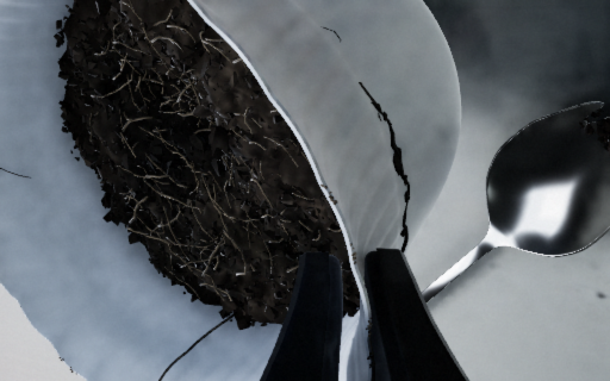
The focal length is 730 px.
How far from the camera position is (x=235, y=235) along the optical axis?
173 mm

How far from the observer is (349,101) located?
12.6 centimetres

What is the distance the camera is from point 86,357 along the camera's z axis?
18.7 cm

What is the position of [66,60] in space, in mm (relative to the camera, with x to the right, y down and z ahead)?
(-57, -31, 175)

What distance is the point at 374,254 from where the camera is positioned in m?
0.123

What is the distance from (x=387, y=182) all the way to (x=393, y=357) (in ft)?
0.130

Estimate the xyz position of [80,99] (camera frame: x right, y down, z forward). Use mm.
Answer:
(-56, -23, 180)

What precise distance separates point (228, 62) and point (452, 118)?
2.03 inches

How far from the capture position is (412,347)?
103mm

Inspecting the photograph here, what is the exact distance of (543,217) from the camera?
8.79 inches

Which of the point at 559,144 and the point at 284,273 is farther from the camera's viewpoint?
the point at 559,144

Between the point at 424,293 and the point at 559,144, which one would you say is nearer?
the point at 559,144

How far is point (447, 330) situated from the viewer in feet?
0.911

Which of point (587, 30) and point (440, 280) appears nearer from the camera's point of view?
point (587, 30)

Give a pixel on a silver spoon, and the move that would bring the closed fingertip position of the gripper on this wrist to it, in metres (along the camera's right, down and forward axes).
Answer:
(558, 154), offset (0.065, -0.028, 0.079)

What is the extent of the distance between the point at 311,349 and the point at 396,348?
0.47 inches

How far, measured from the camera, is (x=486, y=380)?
0.915ft

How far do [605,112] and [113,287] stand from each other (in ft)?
0.464
